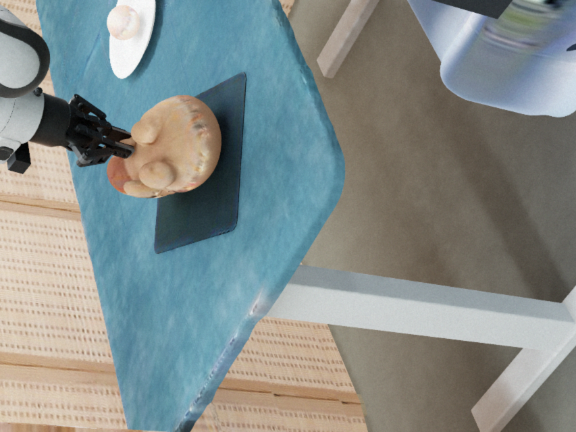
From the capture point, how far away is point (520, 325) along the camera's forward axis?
217.0 cm

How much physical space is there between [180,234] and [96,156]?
0.736ft

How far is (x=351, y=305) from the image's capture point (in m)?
2.005

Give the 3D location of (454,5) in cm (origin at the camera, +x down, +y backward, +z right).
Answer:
(-33.4, -196.2, 26.4)

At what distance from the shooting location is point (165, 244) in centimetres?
205.3

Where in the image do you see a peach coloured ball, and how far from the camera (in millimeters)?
[119,22], 2266 millimeters

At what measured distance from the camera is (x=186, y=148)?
1.850m

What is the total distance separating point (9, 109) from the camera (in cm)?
177.0

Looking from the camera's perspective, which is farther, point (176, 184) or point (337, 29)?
point (337, 29)

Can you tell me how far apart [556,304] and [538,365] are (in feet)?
0.431

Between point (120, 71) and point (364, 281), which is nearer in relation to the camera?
point (364, 281)

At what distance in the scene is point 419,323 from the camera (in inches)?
82.21

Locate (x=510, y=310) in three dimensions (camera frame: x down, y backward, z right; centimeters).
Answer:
(16.4, -214.6, 38.5)

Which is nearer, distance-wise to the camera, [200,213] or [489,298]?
[200,213]

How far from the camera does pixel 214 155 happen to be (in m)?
1.884

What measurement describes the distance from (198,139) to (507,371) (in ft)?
2.788

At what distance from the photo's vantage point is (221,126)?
6.347 ft

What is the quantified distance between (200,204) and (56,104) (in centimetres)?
28.1
